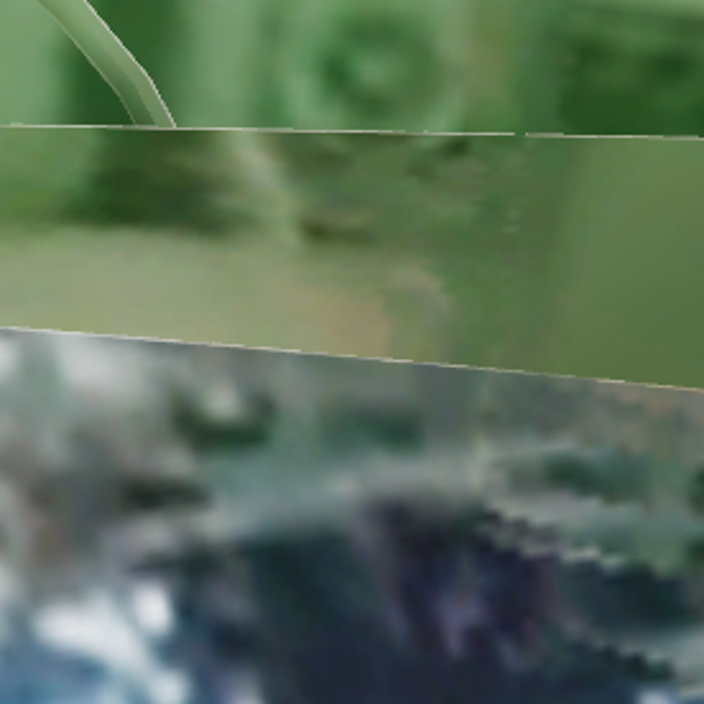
Along the camera's viewing axis, the surface at (223,315) is 54.2 centimetres out.
Seen from the camera, the surface at (286,506) lies at a depth of 48.1 centimetres.
As far as I can tell, the surface at (146,674) is 47.4 centimetres from the camera.
The distance of the surface at (75,457) from the surface at (286,506) is about 1.7 centimetres.
The surface at (496,325) has a depth from the camera of 53.9 centimetres.
In camera coordinates, the surface at (378,605) has a depth of 48.0 centimetres.
Looking through the camera, the surface at (503,554) is about 48.4 centimetres away.
